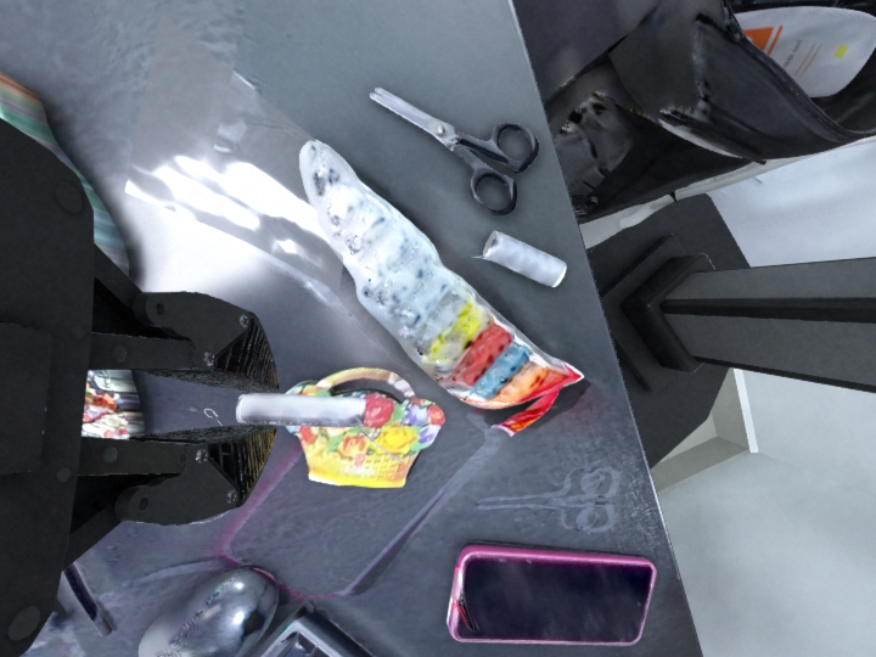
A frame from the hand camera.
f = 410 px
Which way and how far, on each of its three axes, should the hand travel to reach the computer mouse (mm)?
Answer:
64 left, then 147 down, then 88 forward
The phone: nearer than 440 mm to the end effector's fingertips? Yes or no?
Answer:
Yes
